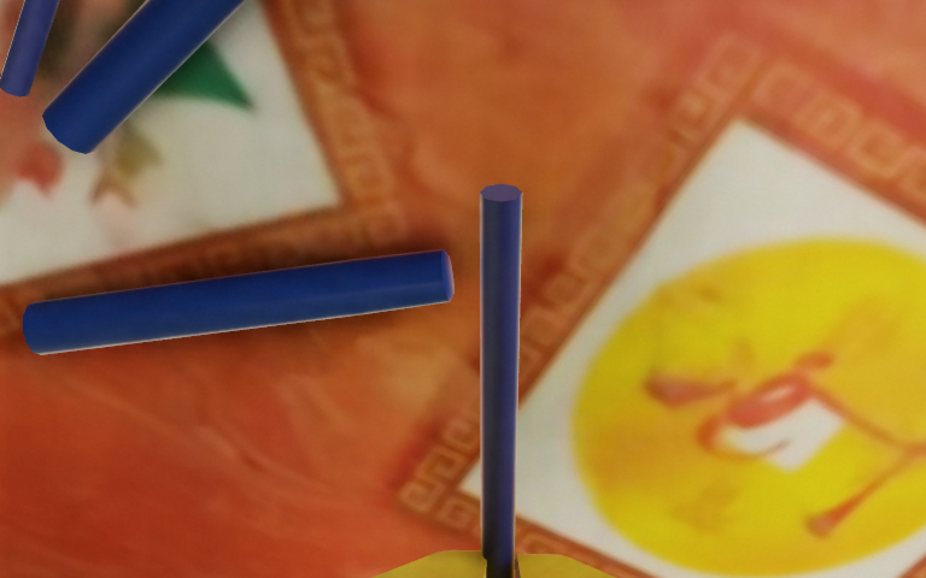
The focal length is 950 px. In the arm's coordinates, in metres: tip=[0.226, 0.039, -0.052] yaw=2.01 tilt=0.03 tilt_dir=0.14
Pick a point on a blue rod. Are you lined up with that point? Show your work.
Blue rod: at (179, 33)
Where the gripper would land: (500, 365)
Gap right in the image ~ -0.033 m
Gap up in the image ~ 0.047 m
Image right, in the arm's axes = (cos(yaw), sin(yaw)) = (cos(2.01), sin(2.01)) = (-0.425, 0.905)
Image up, in the arm's axes = (-sin(yaw), cos(yaw)) = (-0.905, -0.425)
Move = gap right * image right + gap up * image up = -0.033 * (-0.425, 0.905) + 0.047 * (-0.905, -0.425) = (-0.029, -0.050) m
Goal = tip + move = (0.226, 0.039) + (-0.029, -0.050) = (0.197, -0.011) m
Distance to move = sqrt((-0.029)**2 + (-0.050)**2) = 0.058 m
Lined up (within 0.02 m)? 0.058 >= 0.02, so no
